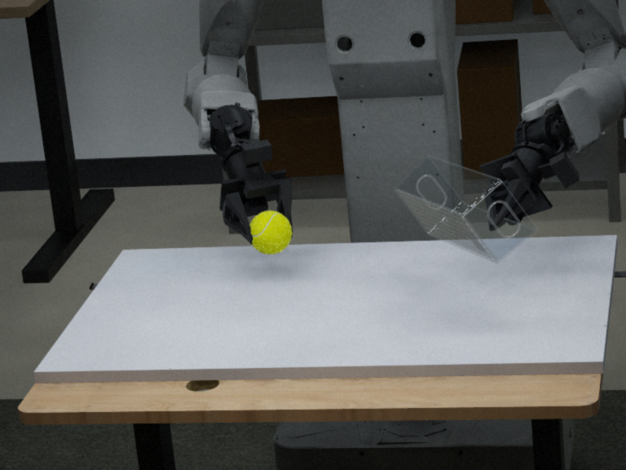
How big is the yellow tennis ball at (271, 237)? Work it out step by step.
Actual size ≈ 6.5 cm
Edge pixels: (269, 210), (273, 253)
Size in the image = sqrt((273 - 269)^2 + (253 - 210)^2) = 43 px
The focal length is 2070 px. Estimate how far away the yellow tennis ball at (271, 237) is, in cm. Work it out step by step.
Depth = focal length * actual size / size in the image = 2070 * 6.5 / 43 = 312.9 cm
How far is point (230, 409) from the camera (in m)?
2.772
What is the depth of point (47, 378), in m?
2.912
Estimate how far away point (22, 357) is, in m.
4.792
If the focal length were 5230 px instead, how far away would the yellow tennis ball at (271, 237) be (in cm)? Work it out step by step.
Depth = focal length * actual size / size in the image = 5230 * 6.5 / 43 = 790.6 cm
